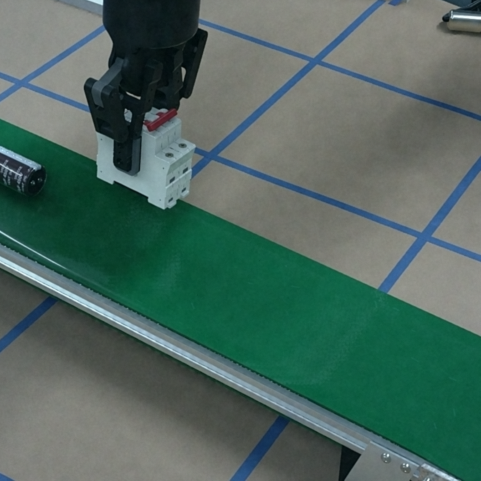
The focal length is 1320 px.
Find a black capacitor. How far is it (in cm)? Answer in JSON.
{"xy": [28, 174], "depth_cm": 116.3}
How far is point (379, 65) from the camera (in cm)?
156.1
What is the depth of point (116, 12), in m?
0.988
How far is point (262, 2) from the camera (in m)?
1.672
